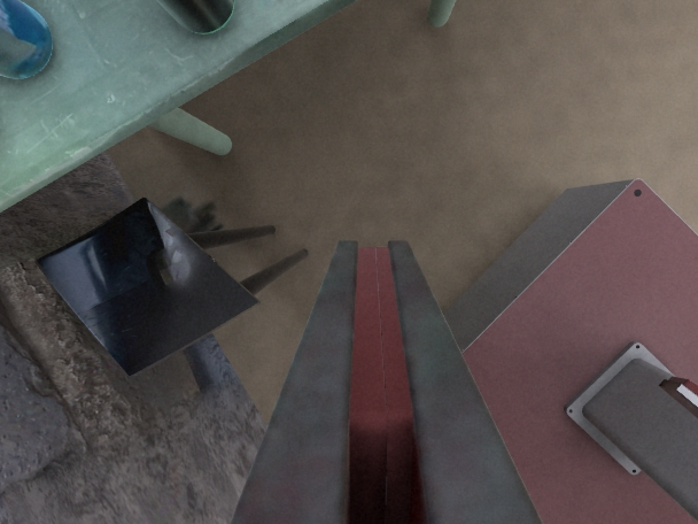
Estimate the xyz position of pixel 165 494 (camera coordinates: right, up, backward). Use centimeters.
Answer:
(-28.2, -35.9, -68.1)

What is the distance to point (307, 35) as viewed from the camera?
3.346 ft

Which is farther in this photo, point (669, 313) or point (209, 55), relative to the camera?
point (669, 313)

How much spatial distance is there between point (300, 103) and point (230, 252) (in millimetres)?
397

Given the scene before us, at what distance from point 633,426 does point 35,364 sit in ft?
2.791

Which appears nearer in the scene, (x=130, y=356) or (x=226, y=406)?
(x=130, y=356)

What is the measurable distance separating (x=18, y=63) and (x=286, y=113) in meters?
0.777

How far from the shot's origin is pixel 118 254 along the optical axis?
1.411 feet

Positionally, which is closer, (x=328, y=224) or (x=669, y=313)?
(x=669, y=313)

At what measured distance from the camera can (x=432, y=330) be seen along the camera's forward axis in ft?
0.147

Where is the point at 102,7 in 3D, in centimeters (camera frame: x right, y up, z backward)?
(-17.8, 18.4, -31.5)

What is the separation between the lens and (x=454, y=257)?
1062 millimetres

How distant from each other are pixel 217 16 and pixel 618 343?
798 mm

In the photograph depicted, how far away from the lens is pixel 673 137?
39.85 inches

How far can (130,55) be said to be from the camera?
318 millimetres

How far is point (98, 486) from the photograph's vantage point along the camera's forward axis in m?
0.582

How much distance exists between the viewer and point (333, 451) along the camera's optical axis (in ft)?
0.097

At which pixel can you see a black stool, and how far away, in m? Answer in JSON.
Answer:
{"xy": [144, 285], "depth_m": 0.430}
